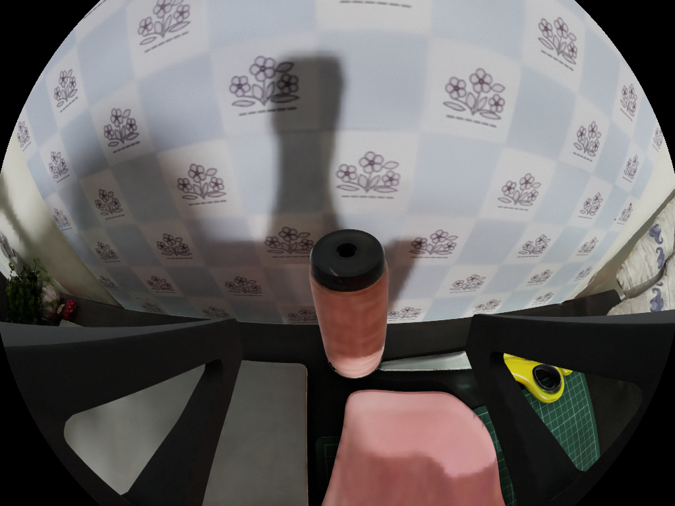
What depth does the camera see the small red ornament near (73, 304) at? Give it in centimetres. Roughly is fine. Leave out the unit. 19
What depth does the camera see pixel (252, 382) at? Give it in centimetres. Roughly is fine. Leave out the unit. 15
What depth does the camera see pixel (314, 319) at? Give it in centimetres. Roughly is fine. Leave out the unit. 20
What depth does the camera see pixel (428, 89) at? Give it in centimetres. Roughly is fine. Leave out the unit. 7
What depth does the camera see pixel (453, 293) at? Give it in centimetres. Roughly is fine. Leave out the unit. 18
What depth does the camera see pixel (214, 82) at? Give it in centimetres. Roughly is fine. Leave out the unit. 7
